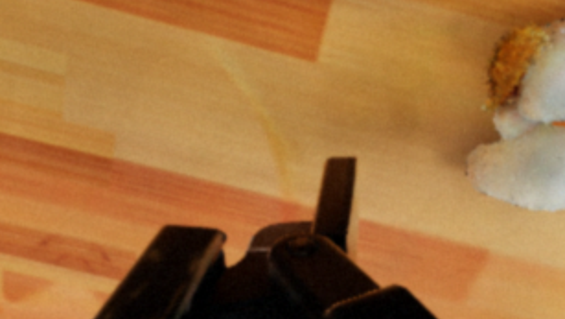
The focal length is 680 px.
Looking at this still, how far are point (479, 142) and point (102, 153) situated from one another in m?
0.139

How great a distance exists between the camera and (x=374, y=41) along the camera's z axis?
0.225 m

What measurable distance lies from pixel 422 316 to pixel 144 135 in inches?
7.29

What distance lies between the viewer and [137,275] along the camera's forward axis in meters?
0.104

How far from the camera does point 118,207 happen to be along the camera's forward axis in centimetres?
28.0

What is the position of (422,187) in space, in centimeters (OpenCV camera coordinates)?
(5.3, 1.0, 25.4)

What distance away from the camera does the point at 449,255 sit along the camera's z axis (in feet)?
0.882

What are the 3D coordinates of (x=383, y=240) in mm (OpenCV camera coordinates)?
(40, 32, 270)

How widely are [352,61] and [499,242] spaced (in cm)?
9.6

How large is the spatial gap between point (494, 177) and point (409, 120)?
0.042 metres

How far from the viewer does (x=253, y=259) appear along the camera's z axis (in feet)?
0.410

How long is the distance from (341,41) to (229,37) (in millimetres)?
38

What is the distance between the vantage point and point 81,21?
0.782 ft

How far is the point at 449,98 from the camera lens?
23.2 cm

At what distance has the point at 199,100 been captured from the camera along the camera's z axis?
0.814 feet

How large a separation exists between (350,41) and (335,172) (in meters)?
0.090

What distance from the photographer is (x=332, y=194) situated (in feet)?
0.454

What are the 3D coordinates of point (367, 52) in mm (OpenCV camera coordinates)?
(29, -36, 228)
